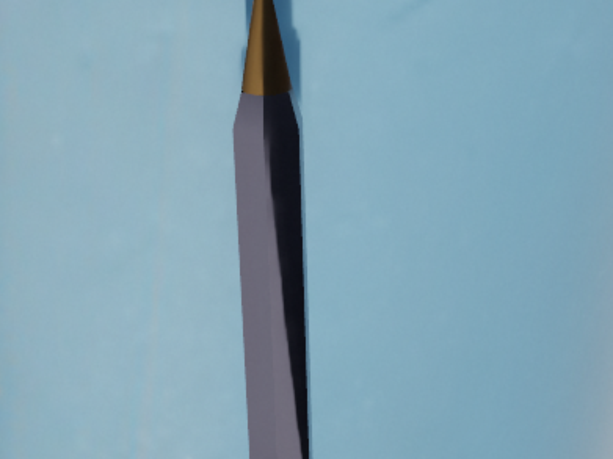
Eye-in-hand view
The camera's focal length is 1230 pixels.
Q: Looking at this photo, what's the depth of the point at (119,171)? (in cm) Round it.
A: 21 cm
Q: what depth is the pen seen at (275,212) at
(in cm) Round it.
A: 14 cm
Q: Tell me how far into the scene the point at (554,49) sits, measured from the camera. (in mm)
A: 237 mm
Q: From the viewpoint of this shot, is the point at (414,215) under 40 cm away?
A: yep
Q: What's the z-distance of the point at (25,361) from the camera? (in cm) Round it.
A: 23 cm
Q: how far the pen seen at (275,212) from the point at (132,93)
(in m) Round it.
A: 0.08 m
